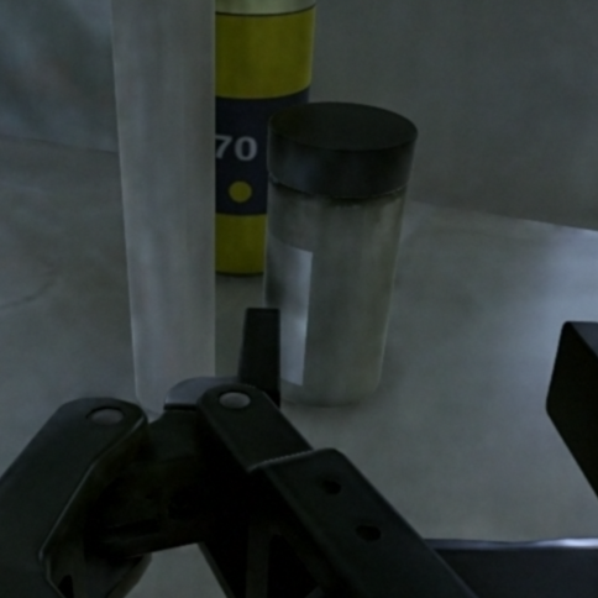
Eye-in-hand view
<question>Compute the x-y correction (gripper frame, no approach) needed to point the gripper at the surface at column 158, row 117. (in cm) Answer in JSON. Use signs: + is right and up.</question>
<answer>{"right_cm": -6.1, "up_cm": 3.6}</answer>
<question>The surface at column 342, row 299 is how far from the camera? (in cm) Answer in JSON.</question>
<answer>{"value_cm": 25.5}</answer>
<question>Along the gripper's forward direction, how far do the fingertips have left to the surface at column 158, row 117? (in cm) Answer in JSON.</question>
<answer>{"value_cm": 6.5}</answer>
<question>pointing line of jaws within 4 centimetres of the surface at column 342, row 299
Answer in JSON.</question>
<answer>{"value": true}</answer>
